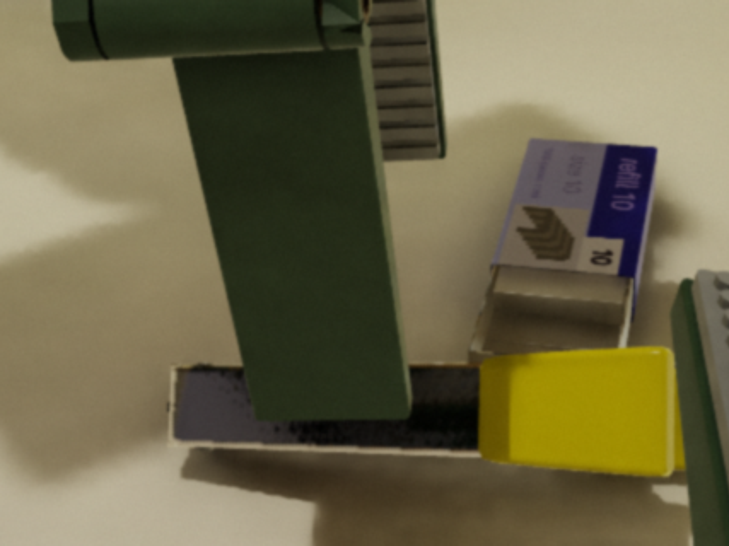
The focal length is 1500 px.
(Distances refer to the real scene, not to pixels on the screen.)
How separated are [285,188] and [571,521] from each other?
9.2 centimetres

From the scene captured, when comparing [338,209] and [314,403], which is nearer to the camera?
[338,209]

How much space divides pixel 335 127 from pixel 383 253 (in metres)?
0.021

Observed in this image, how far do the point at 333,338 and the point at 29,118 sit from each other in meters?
0.197

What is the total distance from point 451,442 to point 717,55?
0.190 metres

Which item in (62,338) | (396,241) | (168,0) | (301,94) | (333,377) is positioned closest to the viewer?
(168,0)

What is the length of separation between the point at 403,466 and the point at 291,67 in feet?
0.347

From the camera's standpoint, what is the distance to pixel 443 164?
1.166 ft

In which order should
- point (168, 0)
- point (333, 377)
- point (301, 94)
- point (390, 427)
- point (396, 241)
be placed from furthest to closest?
point (396, 241) > point (390, 427) > point (333, 377) > point (301, 94) > point (168, 0)

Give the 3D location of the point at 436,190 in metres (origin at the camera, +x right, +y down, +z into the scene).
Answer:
(0.017, -0.019, 0.346)

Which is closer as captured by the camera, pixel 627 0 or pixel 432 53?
pixel 432 53

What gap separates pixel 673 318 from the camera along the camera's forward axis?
16.0cm

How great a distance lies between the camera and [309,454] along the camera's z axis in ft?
0.902

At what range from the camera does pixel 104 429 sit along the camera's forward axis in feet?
0.932

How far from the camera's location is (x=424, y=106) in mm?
274

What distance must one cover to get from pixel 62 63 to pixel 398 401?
22.3 centimetres

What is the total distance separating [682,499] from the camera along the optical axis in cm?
26.0

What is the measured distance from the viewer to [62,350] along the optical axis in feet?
1.000

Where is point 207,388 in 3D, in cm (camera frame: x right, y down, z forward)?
(-2.7, 2.0, 26.3)

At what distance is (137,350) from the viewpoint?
0.303 meters

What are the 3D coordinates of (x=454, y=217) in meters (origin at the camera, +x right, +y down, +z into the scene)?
(0.020, -0.012, 0.337)

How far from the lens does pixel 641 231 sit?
0.305 metres
